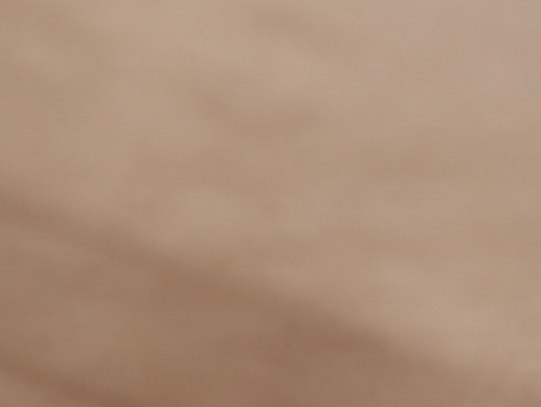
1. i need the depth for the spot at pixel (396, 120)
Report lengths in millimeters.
82 mm
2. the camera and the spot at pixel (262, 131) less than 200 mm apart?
yes
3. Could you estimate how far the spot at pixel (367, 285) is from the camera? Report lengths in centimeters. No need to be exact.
9 cm
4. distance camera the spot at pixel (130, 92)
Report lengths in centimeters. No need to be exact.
8 cm
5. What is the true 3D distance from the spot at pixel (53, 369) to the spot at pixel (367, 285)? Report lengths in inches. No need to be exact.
1 in
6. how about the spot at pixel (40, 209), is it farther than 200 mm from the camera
no
